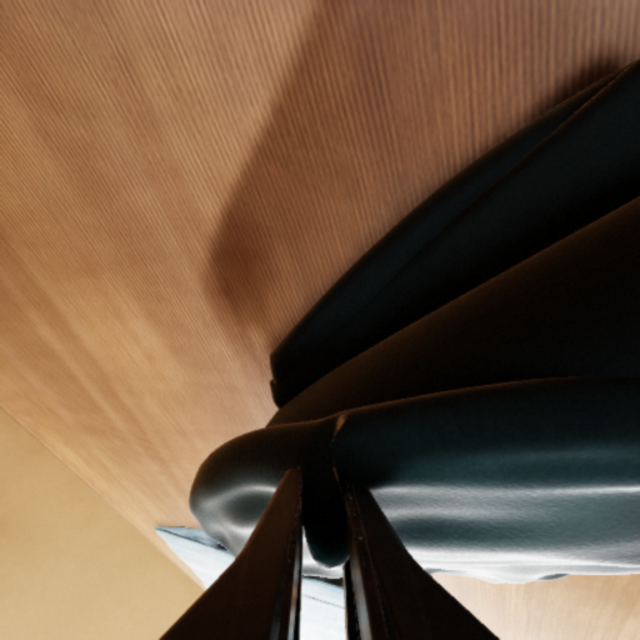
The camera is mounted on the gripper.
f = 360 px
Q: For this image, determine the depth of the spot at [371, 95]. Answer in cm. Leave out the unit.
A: 12.3
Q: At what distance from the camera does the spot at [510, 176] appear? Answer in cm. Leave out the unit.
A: 10.9
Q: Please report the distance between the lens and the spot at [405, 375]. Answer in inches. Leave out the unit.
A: 4.2
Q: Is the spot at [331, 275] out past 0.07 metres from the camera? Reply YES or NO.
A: YES.
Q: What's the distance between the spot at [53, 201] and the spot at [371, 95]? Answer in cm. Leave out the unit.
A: 15.6
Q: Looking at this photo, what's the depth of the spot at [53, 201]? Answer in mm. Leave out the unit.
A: 172
